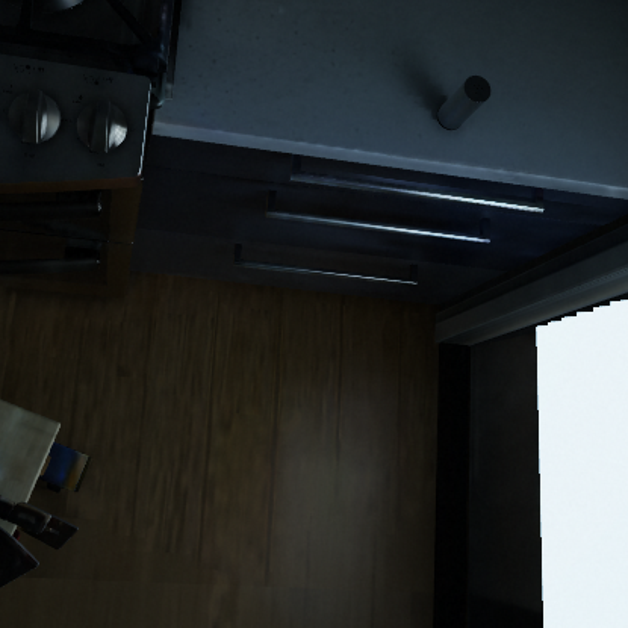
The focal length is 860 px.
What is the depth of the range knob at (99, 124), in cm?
87.8
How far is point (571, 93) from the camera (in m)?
1.061
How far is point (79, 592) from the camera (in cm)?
163.4
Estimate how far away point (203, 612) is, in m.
1.675
